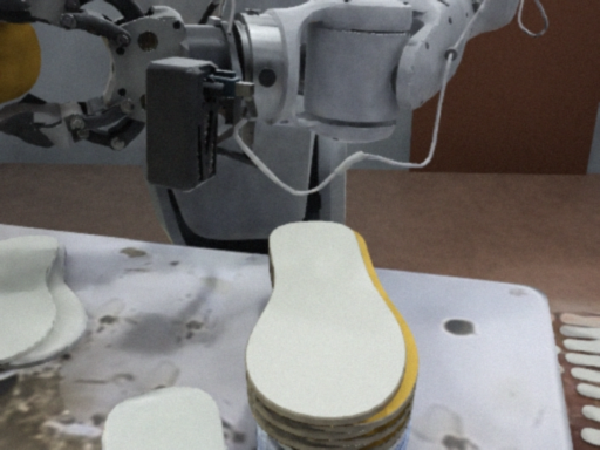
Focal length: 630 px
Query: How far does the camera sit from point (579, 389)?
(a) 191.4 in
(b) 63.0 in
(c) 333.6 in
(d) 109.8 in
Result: (b) 63.0 in
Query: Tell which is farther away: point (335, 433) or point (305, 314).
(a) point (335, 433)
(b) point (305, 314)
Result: (b) point (305, 314)
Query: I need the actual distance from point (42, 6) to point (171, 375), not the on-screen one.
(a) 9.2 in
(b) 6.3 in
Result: (a) 9.2 in
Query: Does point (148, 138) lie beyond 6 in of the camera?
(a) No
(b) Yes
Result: (b) Yes
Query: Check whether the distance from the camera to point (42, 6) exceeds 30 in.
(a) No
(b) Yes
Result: (a) No
